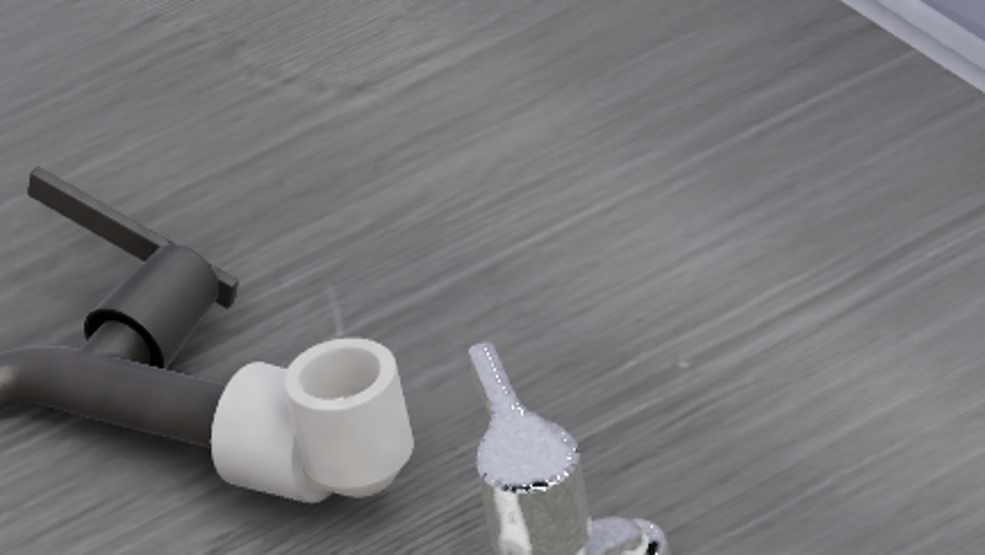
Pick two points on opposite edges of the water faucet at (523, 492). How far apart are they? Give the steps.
Actual span ≈ 3.6 cm
Edge pixels: (486, 526), (577, 444)
Apparent span = √((577 - 486)² + (526 - 444)²) = 122 px
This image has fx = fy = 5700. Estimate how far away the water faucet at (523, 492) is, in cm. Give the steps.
Distance = focal length × actual span / apparent span = 5700 × 3.6 / 122 = 168.2 cm
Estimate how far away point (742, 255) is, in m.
1.810
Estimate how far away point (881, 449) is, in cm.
172.3
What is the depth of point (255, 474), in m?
1.700
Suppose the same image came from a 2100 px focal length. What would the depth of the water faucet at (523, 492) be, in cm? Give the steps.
Distance = focal length × actual span / apparent span = 2100 × 3.6 / 122 = 62.0 cm
